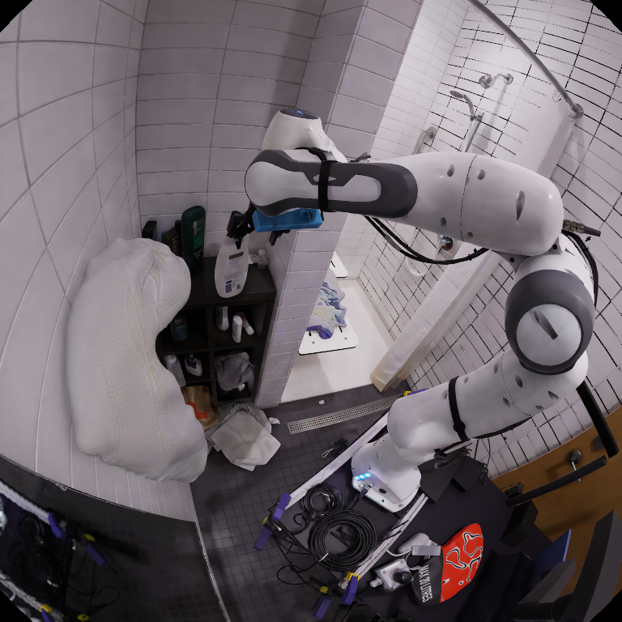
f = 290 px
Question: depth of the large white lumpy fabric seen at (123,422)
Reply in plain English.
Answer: It's roughly 28.0 cm from the lens.

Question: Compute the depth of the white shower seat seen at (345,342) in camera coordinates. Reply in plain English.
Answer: I'd estimate 146.0 cm.

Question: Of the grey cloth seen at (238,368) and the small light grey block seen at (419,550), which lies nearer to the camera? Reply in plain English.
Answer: The small light grey block is nearer.

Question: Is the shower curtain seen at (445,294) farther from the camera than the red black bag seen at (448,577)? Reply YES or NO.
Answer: YES.

